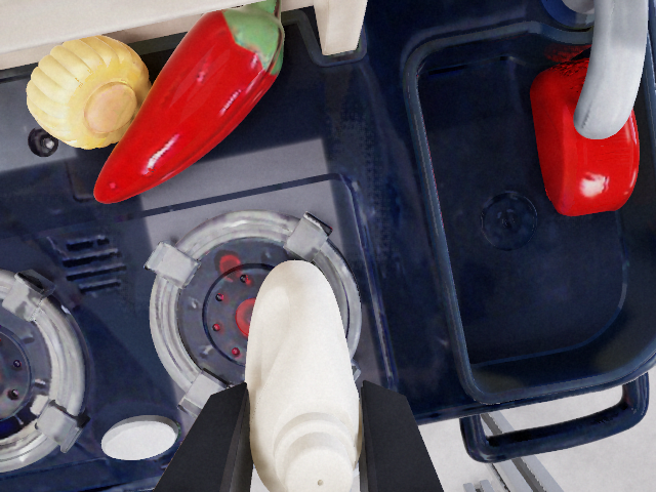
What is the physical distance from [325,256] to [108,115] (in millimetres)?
90

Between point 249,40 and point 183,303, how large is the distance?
0.099 meters

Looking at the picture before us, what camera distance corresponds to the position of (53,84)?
16.2cm

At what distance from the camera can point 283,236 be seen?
198 mm

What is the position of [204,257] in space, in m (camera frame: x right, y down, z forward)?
(-0.047, 0.004, 0.200)

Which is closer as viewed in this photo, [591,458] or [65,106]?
[65,106]

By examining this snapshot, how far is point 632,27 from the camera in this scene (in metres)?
0.157

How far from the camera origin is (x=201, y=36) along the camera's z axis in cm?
16.7

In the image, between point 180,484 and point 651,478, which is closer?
point 180,484

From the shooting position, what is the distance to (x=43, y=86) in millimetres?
163

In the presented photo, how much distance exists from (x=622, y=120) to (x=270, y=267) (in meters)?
0.128

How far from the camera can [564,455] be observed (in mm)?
772

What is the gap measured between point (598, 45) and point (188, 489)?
166 mm

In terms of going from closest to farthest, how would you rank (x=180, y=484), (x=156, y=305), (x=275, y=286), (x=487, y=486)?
(x=180, y=484) → (x=275, y=286) → (x=156, y=305) → (x=487, y=486)

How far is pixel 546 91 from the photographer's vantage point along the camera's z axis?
0.205m

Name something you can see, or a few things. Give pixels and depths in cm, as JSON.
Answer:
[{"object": "grey faucet", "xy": [610, 44], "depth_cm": 15.8}, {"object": "white bottle", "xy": [316, 397], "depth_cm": 11.4}, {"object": "red chili pepper", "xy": [224, 70], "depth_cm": 16.7}]

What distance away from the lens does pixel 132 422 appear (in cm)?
20.4

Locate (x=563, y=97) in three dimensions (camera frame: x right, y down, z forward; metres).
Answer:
(0.088, -0.056, 0.198)
